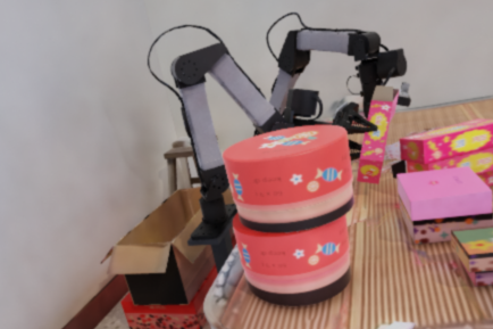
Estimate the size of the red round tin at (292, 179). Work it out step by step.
Physical size ~ 18.8 cm
Endpoints: (230, 190), (352, 170)
Size in the image = sqrt((352 - 230)**2 + (190 - 170)**2) = 124 px
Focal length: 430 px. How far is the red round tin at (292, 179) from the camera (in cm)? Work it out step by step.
Depth = focal length * physical size / size in the image = 430 * 18.8 / 124 = 65.2 cm
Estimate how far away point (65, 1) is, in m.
1.554
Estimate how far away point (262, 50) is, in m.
1.995
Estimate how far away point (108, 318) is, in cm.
162.3
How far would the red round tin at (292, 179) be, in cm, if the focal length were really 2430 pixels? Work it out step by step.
Depth = focal length * physical size / size in the image = 2430 * 18.8 / 124 = 368.4 cm
